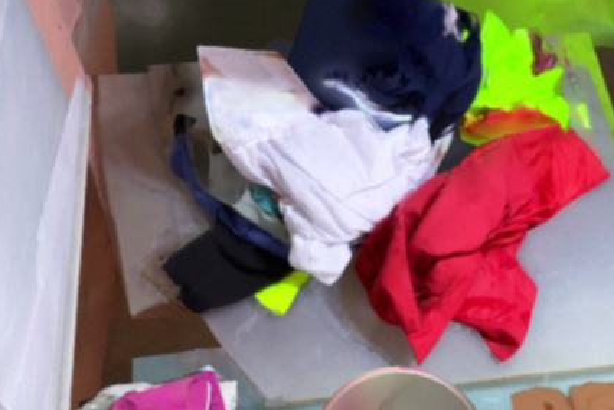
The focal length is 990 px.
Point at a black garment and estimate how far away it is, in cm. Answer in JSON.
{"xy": [218, 260], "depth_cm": 199.7}
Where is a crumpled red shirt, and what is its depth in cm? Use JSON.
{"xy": [417, 246], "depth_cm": 188.9}
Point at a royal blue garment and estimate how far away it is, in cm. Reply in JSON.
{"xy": [216, 214], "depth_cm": 204.5}
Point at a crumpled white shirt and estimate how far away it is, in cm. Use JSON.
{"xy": [291, 132], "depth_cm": 189.8}
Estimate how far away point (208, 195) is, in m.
2.043
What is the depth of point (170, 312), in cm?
197.6
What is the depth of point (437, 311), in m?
1.967
